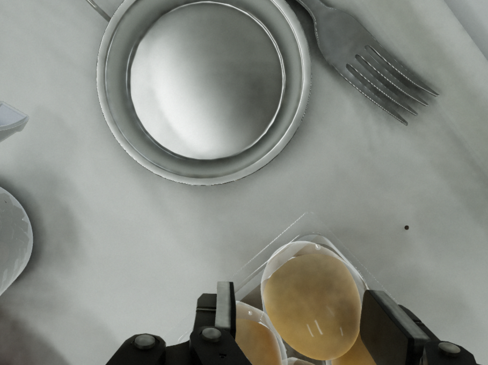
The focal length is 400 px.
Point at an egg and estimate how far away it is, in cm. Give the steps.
Position in the image: (306, 284)
Opposite edges: (274, 328), (356, 287)
Size in pixels = sqrt((356 - 274)**2 + (328 - 287)**2) = 92 px
Physical size ~ 4.0 cm
Distance from the camera = focal length * physical size / size in pixels = 400 * 4.0 / 92 = 17.4 cm
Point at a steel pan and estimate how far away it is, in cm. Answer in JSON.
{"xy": [187, 107], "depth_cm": 21.5}
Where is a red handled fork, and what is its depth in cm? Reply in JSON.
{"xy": [342, 42], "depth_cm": 20.3}
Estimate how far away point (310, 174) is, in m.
0.219
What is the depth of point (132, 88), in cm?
21.5
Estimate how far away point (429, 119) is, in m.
0.210
